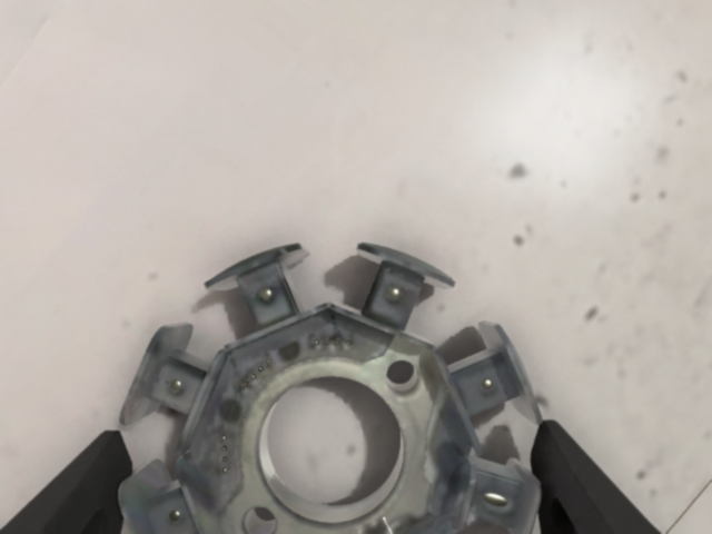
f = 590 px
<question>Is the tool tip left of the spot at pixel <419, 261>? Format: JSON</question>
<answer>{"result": true}</answer>
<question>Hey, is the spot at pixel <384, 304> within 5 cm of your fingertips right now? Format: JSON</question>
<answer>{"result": true}</answer>
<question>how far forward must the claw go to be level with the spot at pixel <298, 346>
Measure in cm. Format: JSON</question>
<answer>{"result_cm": 0.8}</answer>
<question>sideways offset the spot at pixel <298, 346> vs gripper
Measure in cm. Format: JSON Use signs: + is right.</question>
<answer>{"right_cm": -0.6}</answer>
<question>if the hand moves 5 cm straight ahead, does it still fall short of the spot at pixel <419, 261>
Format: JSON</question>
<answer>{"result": false}</answer>
